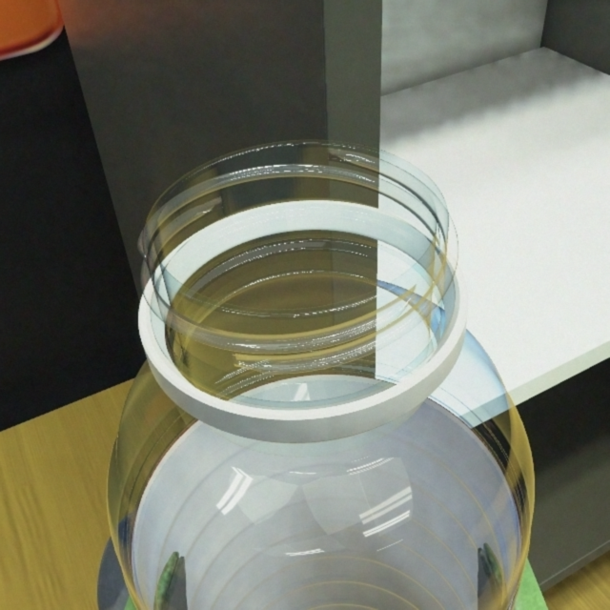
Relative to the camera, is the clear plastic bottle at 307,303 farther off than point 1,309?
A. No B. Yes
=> A. No
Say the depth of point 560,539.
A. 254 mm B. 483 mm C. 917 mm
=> B. 483 mm
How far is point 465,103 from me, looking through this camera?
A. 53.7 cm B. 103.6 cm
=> A. 53.7 cm
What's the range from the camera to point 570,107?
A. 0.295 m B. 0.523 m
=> B. 0.523 m
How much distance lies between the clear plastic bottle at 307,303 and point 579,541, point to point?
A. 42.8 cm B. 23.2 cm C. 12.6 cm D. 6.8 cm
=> A. 42.8 cm
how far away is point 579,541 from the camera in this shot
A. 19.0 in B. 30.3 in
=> A. 19.0 in
